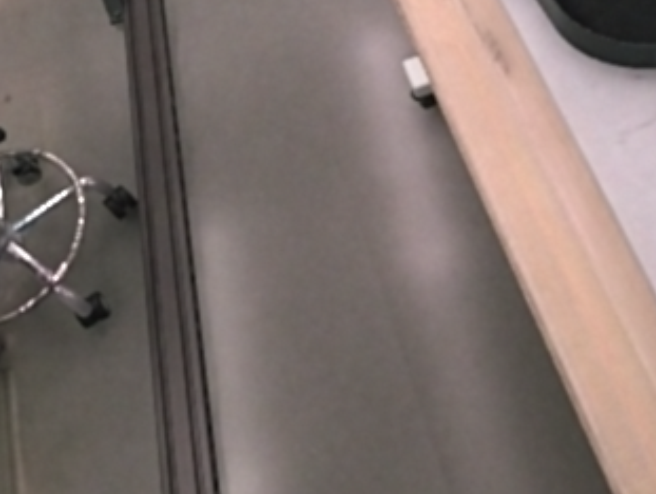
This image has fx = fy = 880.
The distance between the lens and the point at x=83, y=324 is 1.41 m.
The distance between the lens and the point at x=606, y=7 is 0.72 m.
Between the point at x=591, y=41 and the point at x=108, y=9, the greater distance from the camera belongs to the point at x=108, y=9.
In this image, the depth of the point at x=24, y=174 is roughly 1.55 m.
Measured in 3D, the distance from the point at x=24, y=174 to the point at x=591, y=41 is 1.15 m.
